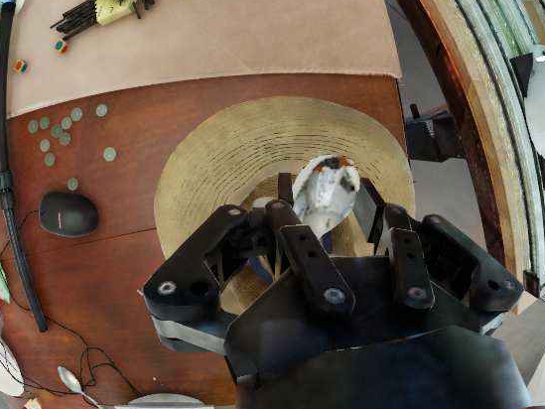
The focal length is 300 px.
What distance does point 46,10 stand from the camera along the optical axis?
307mm

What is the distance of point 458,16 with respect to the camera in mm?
265

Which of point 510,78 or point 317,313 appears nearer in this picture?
point 317,313

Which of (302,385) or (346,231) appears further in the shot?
(346,231)

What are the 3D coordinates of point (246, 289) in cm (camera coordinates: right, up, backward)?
(-3.3, -10.9, -36.9)

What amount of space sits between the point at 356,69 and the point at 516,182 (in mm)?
262

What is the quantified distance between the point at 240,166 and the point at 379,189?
13.3 centimetres

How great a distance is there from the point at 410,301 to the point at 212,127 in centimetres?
20.1

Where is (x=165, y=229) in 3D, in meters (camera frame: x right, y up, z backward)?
(-0.100, -0.023, -0.264)

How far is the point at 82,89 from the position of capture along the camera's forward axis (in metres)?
0.338

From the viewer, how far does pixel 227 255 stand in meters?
0.131

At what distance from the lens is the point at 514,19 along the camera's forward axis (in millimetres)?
237

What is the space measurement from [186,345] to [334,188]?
0.392ft

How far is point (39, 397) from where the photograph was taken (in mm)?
429

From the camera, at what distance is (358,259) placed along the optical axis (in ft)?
0.332

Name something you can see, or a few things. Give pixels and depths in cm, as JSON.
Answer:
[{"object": "black computer mouse", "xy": [59, 214], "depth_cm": 33.4}, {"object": "long black stick", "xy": [9, 204], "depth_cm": 33.0}]

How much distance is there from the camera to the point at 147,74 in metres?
0.340

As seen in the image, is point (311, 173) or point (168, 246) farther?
point (168, 246)
